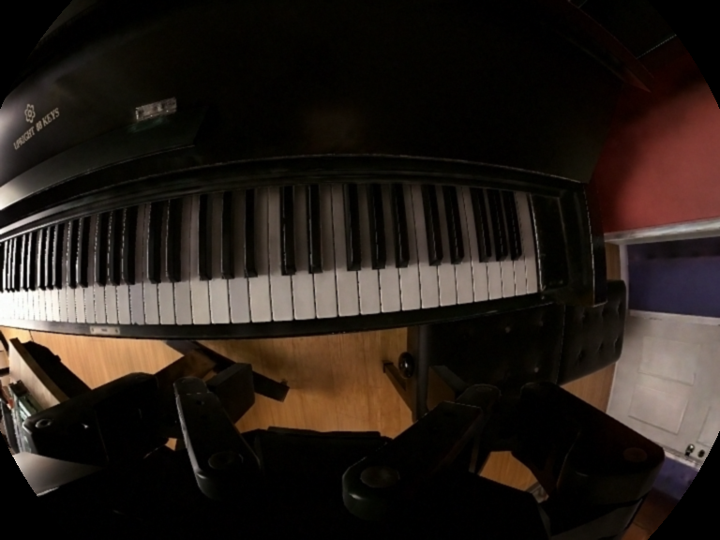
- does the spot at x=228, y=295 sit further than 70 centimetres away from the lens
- no
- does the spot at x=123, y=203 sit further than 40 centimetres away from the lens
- no
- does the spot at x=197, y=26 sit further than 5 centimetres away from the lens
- yes
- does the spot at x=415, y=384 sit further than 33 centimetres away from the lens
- yes
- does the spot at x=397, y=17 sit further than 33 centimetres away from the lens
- no
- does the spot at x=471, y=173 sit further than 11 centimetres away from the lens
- yes
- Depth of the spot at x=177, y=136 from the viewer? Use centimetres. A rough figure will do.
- 16 centimetres, roughly.
